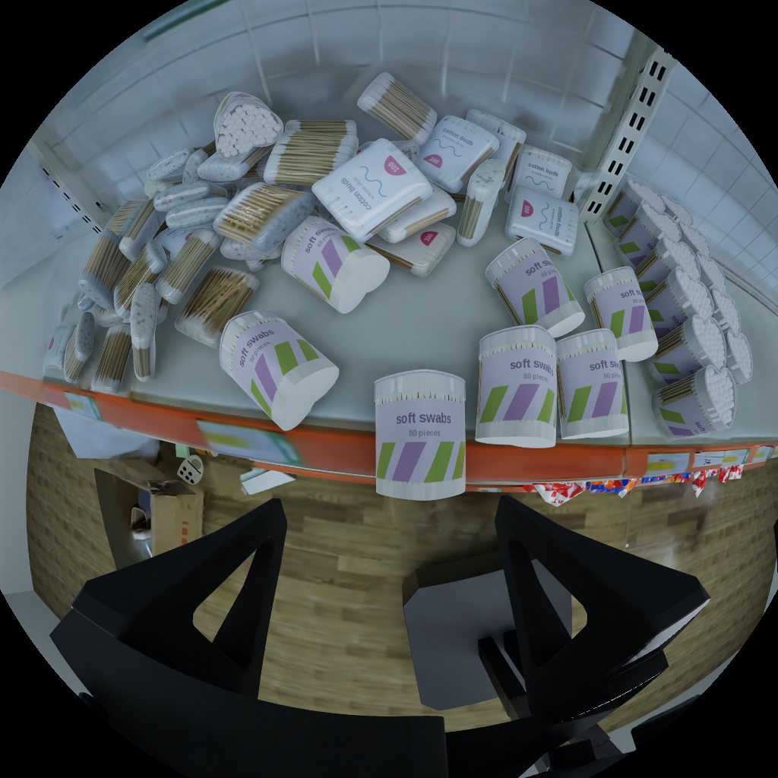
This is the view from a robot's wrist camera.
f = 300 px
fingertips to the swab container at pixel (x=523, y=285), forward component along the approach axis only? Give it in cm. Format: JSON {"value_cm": 14.7}
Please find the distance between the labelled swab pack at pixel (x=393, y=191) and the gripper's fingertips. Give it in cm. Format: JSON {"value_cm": 21.1}
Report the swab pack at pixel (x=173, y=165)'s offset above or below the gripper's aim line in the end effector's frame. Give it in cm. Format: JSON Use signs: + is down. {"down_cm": -23.3}
